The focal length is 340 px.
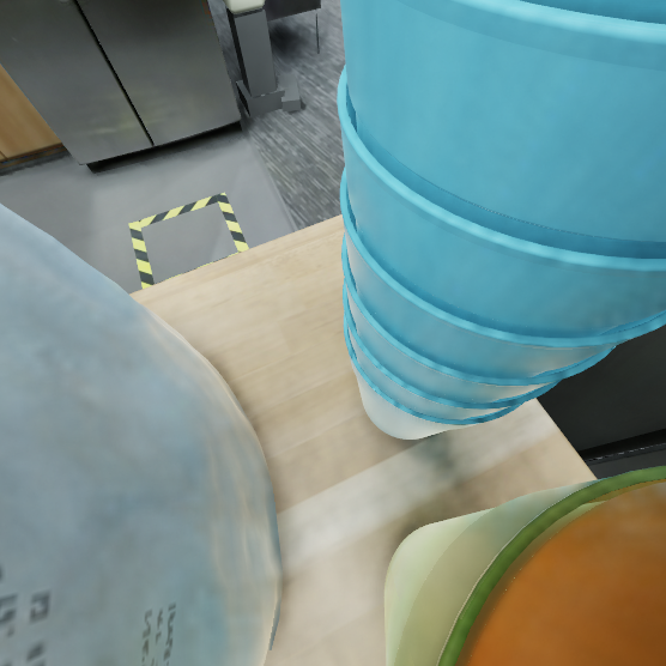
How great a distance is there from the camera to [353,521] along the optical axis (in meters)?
0.178

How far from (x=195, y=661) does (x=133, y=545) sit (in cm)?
3.6

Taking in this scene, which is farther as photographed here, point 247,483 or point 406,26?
point 247,483

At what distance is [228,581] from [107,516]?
58 mm

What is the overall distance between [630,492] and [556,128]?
4.3 cm

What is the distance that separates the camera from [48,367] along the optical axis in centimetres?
6.7

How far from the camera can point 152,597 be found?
7.1cm

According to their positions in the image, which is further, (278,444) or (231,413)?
(278,444)

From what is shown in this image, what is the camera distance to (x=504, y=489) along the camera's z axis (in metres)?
0.182

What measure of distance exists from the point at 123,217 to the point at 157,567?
1.966 m

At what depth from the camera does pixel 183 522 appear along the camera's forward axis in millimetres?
88

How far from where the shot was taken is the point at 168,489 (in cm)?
8.6

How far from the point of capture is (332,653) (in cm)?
15.7

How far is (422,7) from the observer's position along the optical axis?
0.087 ft

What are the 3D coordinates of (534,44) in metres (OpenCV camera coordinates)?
(0.014, -0.020, 0.023)

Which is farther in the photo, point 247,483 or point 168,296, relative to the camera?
point 168,296

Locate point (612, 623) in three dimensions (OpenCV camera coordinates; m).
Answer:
(0.019, 0.020, 0.025)

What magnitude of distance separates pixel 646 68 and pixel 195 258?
166.1 cm

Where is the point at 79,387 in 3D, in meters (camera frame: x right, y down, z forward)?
(-0.055, 0.011, 0.073)

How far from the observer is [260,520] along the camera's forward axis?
0.507 ft

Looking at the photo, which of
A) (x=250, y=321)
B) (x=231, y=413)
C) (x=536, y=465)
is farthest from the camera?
(x=250, y=321)

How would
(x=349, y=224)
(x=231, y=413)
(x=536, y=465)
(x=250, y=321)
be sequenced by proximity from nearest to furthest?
(x=349, y=224) < (x=231, y=413) < (x=536, y=465) < (x=250, y=321)

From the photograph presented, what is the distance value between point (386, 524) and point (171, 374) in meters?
0.128
